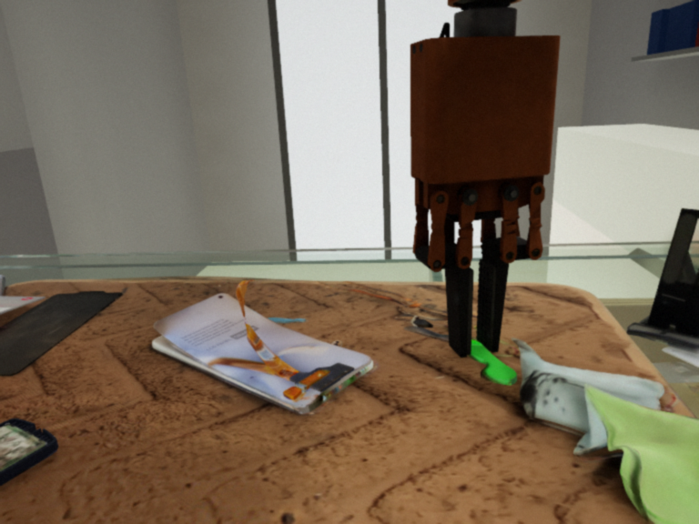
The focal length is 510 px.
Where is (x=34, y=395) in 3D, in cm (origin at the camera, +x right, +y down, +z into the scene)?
(-21.1, 8.9, 34.3)

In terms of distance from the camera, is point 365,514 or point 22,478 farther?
point 22,478

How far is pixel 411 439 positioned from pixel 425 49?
21.7cm

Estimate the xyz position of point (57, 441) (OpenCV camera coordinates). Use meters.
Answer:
(-0.167, 0.103, 0.293)

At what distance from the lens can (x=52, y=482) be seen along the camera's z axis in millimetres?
261

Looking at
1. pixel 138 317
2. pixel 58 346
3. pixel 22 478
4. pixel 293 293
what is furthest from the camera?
pixel 293 293

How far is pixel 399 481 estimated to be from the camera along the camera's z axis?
0.820ft

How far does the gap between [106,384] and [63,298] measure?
0.680 feet

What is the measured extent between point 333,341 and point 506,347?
0.423 ft

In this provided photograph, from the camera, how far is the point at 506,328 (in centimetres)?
40.5

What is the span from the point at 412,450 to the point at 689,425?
13.8 cm

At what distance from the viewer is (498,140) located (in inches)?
12.08

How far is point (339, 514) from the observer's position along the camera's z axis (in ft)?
0.761

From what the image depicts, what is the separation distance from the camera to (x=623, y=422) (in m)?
0.263

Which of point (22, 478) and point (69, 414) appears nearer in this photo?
point (22, 478)

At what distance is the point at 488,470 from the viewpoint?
254mm

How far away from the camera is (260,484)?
0.829 ft
